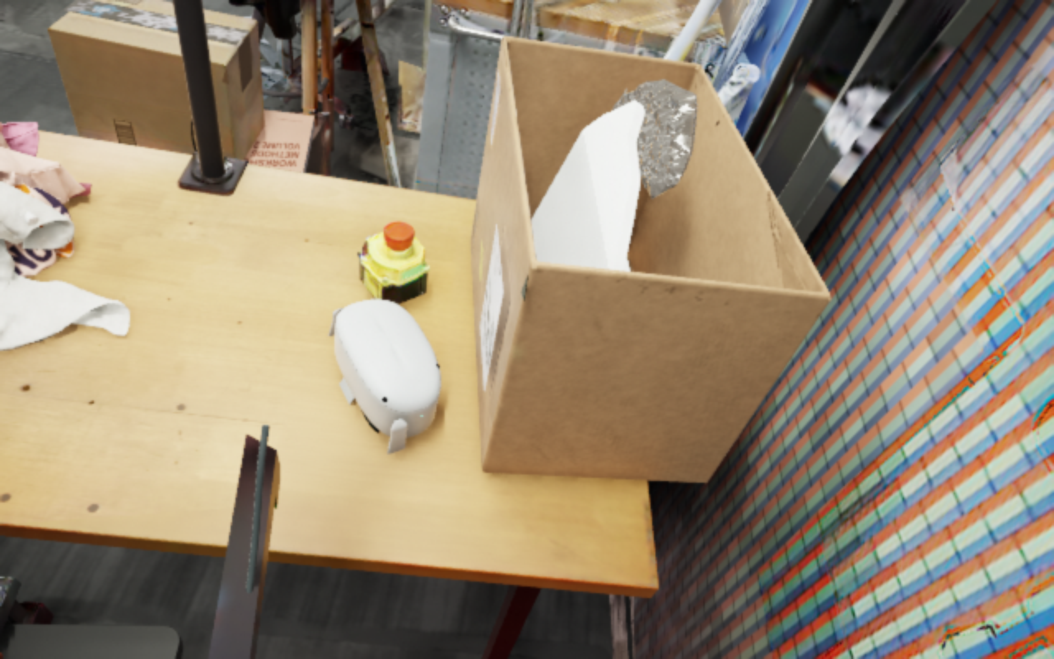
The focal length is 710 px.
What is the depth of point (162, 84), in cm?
139.4
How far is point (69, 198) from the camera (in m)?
0.952
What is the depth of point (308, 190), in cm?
105.4
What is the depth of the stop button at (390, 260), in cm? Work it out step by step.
True span ~ 9.5 cm
Edge pixels: (380, 232), (406, 301)
Span in pixels = sqrt((406 - 380)**2 + (301 - 232)**2) = 74 px
Depth = focal length * true span / span in pixels = 710 * 9.5 / 74 = 91.1 cm
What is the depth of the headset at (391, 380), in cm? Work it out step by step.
True span ~ 16.9 cm
Edge pixels: (354, 303), (418, 433)
Span in pixels = sqrt((418 - 354)**2 + (433 - 303)**2) = 145 px
Depth = focal length * true span / span in pixels = 710 * 16.9 / 145 = 82.8 cm
